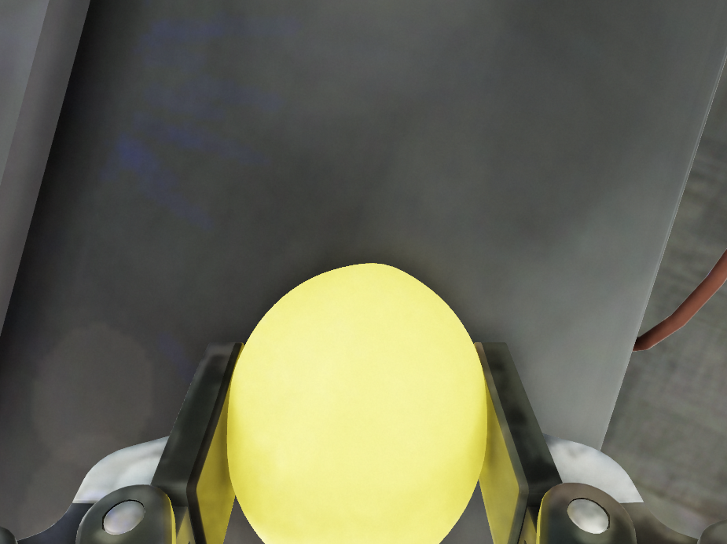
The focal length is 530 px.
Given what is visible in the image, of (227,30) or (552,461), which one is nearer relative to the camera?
(552,461)

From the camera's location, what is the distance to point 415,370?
86 millimetres

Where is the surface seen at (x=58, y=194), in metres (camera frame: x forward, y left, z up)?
(0.142, 0.082, 0.021)

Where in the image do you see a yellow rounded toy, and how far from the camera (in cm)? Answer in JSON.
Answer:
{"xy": [350, 449], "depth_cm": 8.2}

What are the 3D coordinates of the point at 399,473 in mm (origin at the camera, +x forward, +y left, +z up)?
(83, -6, -32)

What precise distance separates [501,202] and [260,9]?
7.9cm

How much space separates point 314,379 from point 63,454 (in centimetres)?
10.0

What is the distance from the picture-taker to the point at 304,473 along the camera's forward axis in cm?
8.3

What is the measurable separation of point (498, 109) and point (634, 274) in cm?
5.2

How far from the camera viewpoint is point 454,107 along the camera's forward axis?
0.131m

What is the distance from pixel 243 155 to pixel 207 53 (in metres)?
0.028

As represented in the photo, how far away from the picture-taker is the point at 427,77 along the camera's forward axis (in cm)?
13.1

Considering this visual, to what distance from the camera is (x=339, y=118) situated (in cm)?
13.4

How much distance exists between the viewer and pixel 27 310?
0.144 m

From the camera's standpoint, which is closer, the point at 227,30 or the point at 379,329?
the point at 379,329

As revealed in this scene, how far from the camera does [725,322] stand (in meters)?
0.842

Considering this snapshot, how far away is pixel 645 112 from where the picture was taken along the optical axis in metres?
0.126

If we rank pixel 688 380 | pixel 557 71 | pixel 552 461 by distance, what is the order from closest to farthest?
1. pixel 552 461
2. pixel 557 71
3. pixel 688 380
